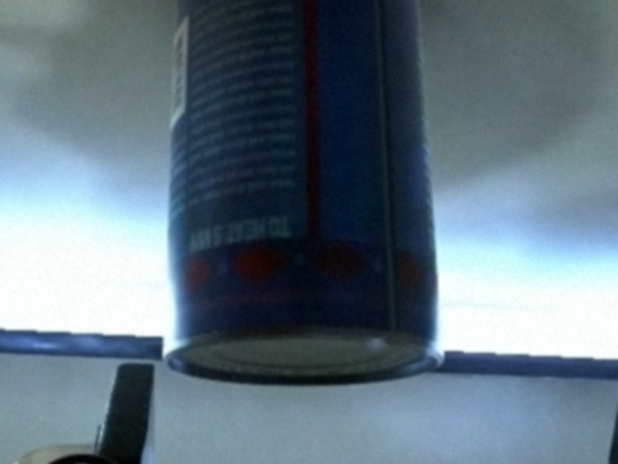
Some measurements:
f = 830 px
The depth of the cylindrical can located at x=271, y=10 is 8.5 in.
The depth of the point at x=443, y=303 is 25.0 in.
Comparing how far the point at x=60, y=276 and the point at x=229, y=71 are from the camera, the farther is the point at x=60, y=276.
